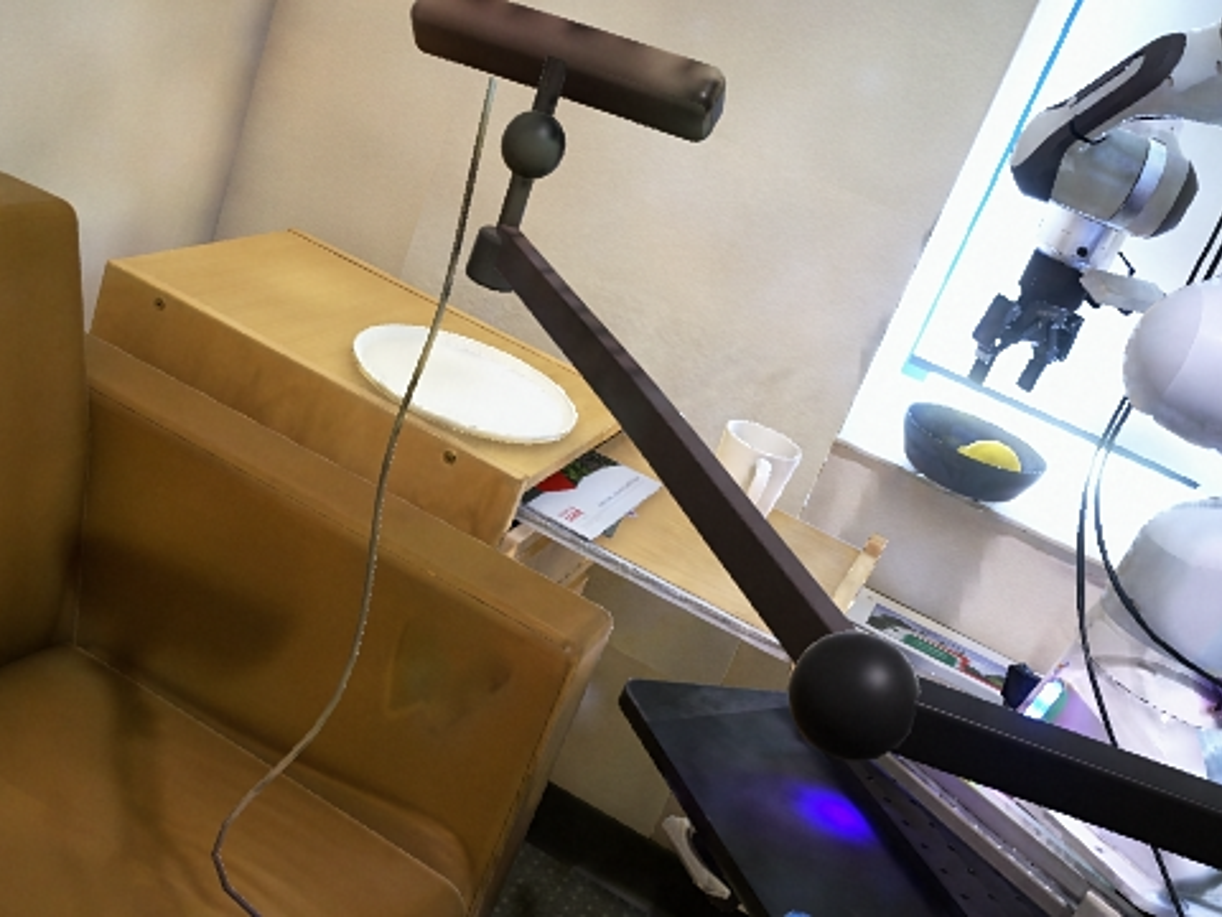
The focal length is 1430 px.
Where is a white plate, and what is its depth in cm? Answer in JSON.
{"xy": [454, 368], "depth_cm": 165.9}
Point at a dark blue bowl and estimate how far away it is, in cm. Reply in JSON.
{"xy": [961, 429], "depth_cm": 184.3}
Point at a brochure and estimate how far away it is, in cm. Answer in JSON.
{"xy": [604, 490], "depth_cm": 158.8}
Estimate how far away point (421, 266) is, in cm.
199.9
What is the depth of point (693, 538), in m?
1.565
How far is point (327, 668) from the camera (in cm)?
137.1
